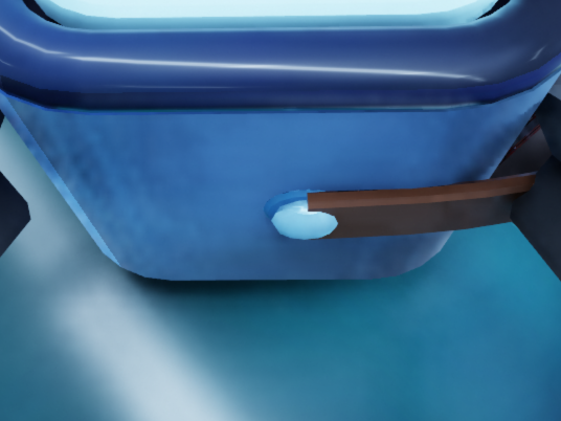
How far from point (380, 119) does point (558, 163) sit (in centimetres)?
3.2

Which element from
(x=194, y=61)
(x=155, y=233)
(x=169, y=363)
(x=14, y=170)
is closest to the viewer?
(x=194, y=61)

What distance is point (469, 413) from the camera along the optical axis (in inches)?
4.94

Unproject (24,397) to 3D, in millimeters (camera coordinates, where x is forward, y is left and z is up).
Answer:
(125, 56, -41)

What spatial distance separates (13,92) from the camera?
70mm

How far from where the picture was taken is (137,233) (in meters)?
0.10

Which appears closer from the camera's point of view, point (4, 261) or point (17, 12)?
point (17, 12)

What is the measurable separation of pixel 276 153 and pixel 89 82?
2.6 cm

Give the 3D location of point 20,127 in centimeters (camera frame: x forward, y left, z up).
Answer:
(8.0, 3.6, 1.2)

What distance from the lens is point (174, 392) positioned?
0.13 metres

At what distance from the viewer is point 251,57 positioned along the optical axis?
0.07 m

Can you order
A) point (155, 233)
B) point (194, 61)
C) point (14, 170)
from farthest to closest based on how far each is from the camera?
point (14, 170) > point (155, 233) > point (194, 61)

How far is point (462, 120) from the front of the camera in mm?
73

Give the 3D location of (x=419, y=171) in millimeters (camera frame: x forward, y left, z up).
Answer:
(83, -20, 6)

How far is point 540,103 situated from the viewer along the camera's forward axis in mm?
82

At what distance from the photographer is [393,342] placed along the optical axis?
132 millimetres

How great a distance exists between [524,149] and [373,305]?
996 millimetres

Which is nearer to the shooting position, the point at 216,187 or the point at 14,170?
the point at 216,187

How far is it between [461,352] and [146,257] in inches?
2.85

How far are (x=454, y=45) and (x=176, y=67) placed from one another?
32mm

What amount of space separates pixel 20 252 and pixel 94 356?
0.108ft

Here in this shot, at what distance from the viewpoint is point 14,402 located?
4.91 inches
